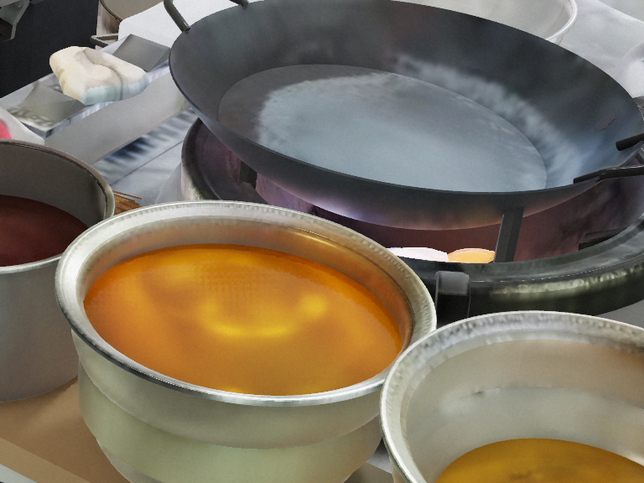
Prompt: What's the z-distance of the cream folded cloth at (96, 82) from the camera?
Response: 160 cm

Prompt: Which is nearer to us in this shot, the black wok at (325, 85) or pixel (58, 296)?
Response: Pixel (58, 296)

Prompt: Am I right that pixel (277, 14) is closer to the camera than pixel (625, 438), or not? Yes or no?
Response: No

Prompt: i need the depth for pixel (345, 366)
Response: 108 cm

